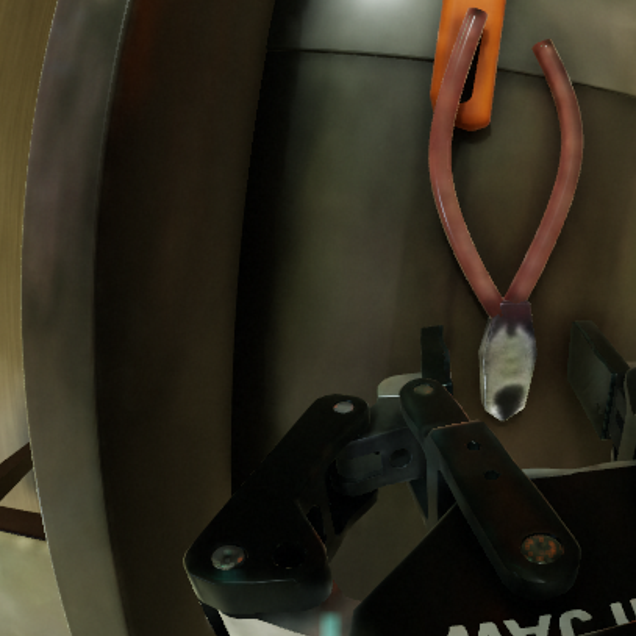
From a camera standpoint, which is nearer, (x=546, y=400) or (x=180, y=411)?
(x=180, y=411)

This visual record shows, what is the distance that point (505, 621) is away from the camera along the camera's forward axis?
0.06m

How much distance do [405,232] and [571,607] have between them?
127 millimetres

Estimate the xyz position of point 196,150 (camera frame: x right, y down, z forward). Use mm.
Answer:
(-33, -43, 133)

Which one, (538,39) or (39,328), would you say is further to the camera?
(538,39)

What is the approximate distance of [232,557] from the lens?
80 millimetres

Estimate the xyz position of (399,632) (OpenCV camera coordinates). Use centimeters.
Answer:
(1.0, 4.3, 6.4)

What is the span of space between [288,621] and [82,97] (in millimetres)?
101

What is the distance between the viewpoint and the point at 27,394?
0.351ft

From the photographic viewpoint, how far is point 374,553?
0.19 m

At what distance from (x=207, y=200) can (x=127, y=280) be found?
44mm

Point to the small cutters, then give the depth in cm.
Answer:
(503,343), 15.7 cm

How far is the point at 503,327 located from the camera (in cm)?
15.7

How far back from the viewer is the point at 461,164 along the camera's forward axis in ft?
0.53

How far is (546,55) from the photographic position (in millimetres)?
142

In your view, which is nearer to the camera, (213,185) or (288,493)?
(288,493)

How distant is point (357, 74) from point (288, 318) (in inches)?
3.30

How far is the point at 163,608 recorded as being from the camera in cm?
13.6
